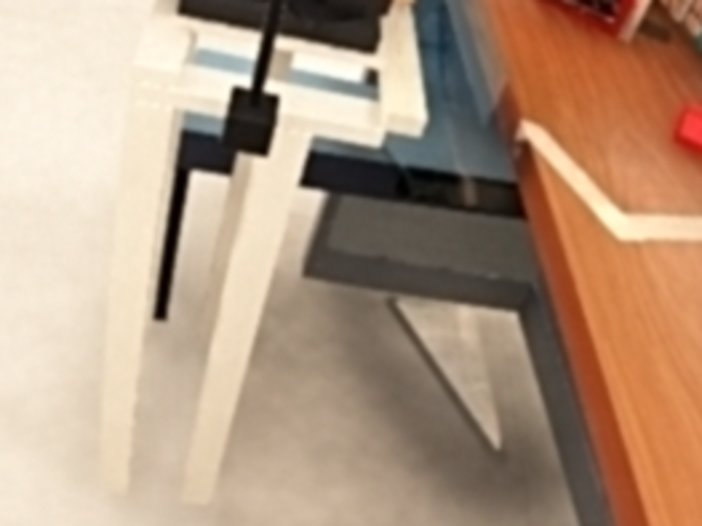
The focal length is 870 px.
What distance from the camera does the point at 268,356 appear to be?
1460mm

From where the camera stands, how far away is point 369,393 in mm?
1460

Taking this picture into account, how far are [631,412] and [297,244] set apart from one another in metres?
1.13

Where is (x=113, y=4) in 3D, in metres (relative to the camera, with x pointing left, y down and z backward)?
(0.593, -0.621, -2.028)

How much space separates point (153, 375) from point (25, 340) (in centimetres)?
21.5

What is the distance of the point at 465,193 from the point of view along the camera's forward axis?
1197mm

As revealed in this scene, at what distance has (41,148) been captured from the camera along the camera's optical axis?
64.53 inches

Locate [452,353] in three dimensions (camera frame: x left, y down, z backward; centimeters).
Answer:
(-18.1, 16.5, -156.4)

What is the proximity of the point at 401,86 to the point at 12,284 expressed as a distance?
923 mm

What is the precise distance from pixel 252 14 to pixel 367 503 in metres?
0.83

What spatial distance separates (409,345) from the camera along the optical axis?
61.15 inches

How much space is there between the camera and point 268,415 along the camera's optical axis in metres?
1.38

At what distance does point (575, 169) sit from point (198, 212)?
1.02 m

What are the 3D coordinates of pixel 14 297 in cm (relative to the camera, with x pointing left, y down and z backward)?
(56.1, 7.1, -139.4)

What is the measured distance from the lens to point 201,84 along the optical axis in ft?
2.35

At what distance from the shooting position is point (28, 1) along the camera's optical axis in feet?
6.38

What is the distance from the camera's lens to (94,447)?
1.26 meters
